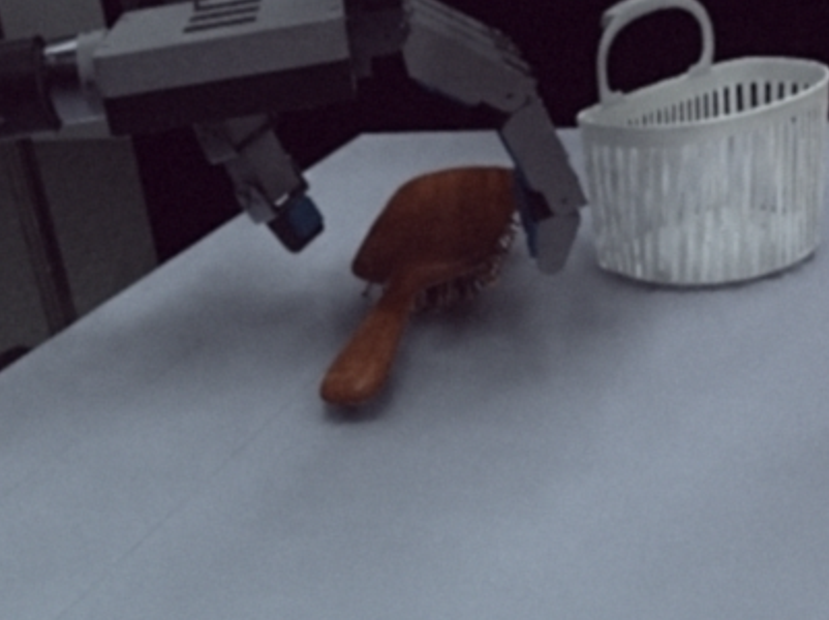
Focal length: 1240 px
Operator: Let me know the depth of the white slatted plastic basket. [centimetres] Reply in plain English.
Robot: About 64.7 centimeters from the camera.
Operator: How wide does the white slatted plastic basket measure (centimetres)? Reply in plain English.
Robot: Best guess: 12.6 centimeters.
